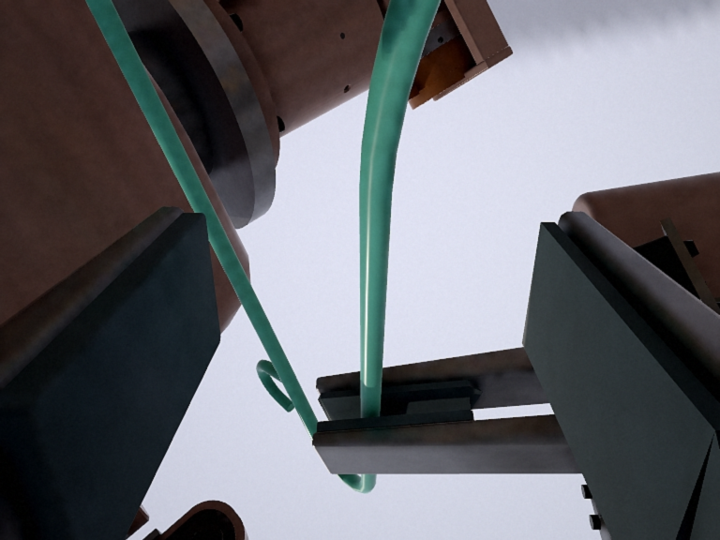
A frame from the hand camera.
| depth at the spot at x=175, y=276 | 6.4 cm |
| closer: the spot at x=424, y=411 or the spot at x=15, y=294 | the spot at x=424, y=411 |
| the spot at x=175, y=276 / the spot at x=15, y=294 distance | 16.5 cm |
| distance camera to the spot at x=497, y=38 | 38.9 cm |
